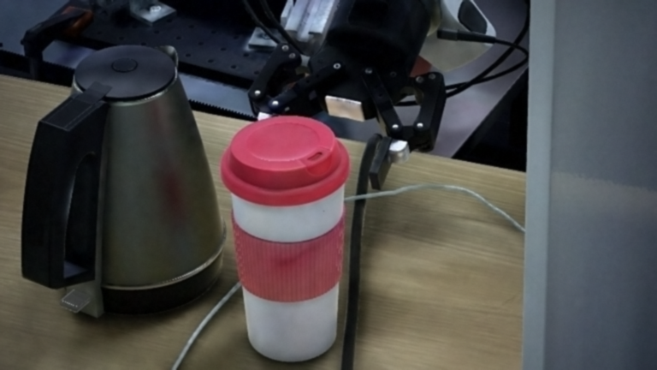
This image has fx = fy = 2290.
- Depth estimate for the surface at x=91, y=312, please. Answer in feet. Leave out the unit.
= 5.9
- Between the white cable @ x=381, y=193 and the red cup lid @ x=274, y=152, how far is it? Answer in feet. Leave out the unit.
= 0.8
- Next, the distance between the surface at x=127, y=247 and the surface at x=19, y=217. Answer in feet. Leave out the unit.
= 0.6
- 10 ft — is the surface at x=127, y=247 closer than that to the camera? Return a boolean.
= true
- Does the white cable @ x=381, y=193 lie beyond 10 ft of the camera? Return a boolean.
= false
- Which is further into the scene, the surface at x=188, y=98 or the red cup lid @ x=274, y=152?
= surface at x=188, y=98
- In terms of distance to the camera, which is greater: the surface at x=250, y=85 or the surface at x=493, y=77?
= surface at x=250, y=85
